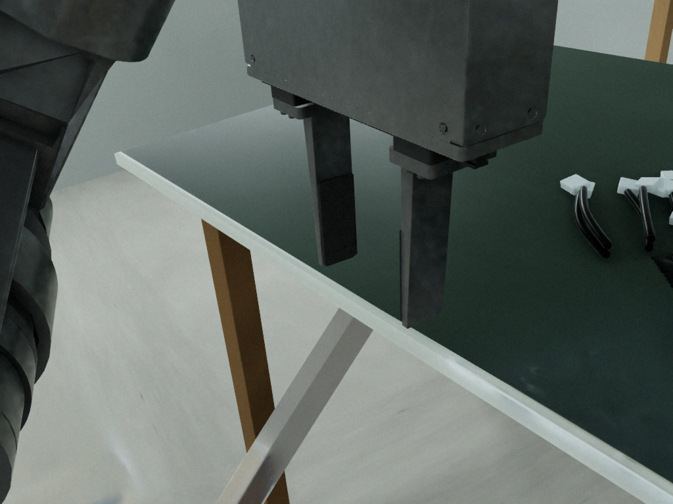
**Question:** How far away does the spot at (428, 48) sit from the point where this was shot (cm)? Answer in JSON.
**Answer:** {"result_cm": 23.1}

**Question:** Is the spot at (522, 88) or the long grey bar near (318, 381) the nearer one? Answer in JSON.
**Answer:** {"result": "spot at (522, 88)"}

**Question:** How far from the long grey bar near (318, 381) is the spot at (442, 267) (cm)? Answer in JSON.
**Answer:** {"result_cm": 48.6}

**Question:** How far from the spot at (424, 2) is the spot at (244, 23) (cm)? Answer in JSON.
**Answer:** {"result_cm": 14.1}

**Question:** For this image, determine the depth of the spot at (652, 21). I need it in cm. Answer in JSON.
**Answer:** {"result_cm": 183.6}

